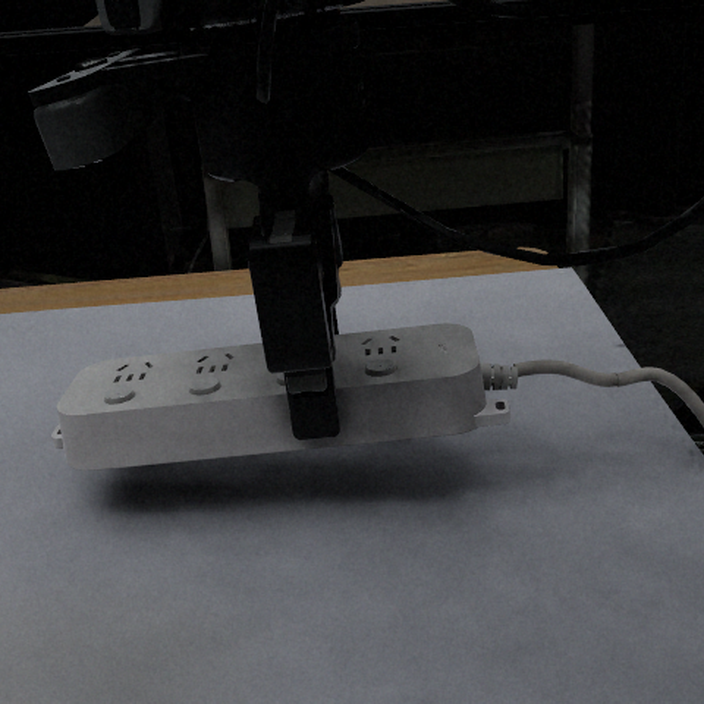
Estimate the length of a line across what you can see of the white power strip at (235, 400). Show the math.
Actual span ~ 21.8 cm
Opposite edges: (58, 418), (517, 372)
Apparent span = sqrt((517 - 58)**2 + (418 - 372)**2) = 461 px
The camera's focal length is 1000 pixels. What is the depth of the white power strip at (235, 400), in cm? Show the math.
Distance = focal length * actual span / apparent span = 1000 * 21.8 / 461 = 47.3 cm
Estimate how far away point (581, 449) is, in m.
0.524
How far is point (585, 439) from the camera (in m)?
0.533
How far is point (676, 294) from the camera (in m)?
2.272
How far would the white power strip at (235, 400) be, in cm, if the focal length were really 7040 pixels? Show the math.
Distance = focal length * actual span / apparent span = 7040 * 21.8 / 461 = 332.9 cm
